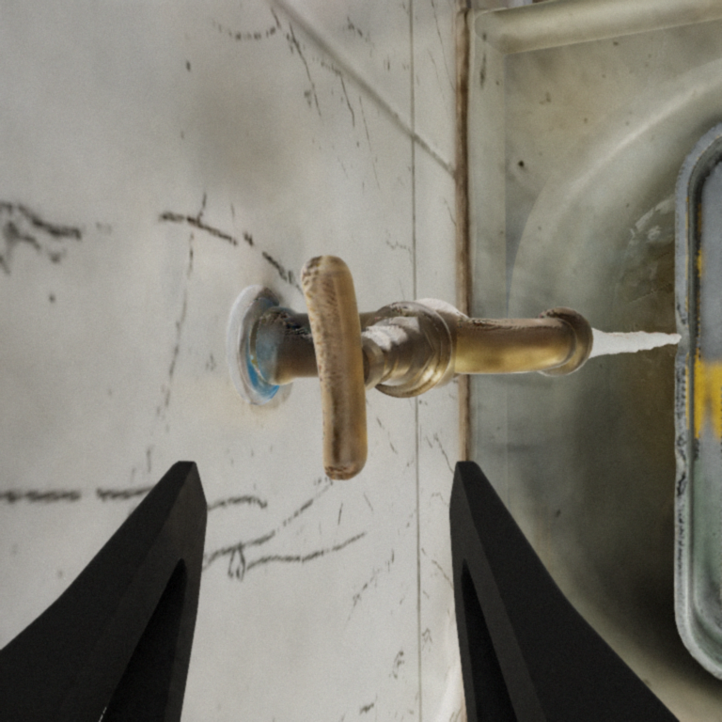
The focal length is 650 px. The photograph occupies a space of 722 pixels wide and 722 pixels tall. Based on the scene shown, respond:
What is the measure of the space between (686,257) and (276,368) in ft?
1.298

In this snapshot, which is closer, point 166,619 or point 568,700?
point 568,700

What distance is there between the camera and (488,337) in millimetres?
184

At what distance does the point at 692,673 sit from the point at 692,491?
13.9cm

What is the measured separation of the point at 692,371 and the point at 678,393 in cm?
3.6

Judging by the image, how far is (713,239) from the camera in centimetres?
50.9

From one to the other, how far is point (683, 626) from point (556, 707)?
20.52 inches

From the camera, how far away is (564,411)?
565 mm

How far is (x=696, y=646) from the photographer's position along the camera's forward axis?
497 mm

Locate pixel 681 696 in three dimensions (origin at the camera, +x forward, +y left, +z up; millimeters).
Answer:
(492, -240, -252)

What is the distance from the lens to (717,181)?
50.6cm

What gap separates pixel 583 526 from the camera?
0.571m

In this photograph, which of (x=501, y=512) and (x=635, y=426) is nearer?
(x=501, y=512)

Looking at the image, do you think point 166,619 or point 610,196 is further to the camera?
point 610,196

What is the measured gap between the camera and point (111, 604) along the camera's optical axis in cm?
7.4

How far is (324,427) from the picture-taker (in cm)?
13.5

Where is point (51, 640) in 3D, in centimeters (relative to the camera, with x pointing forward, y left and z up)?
(6.9, 3.3, -3.0)
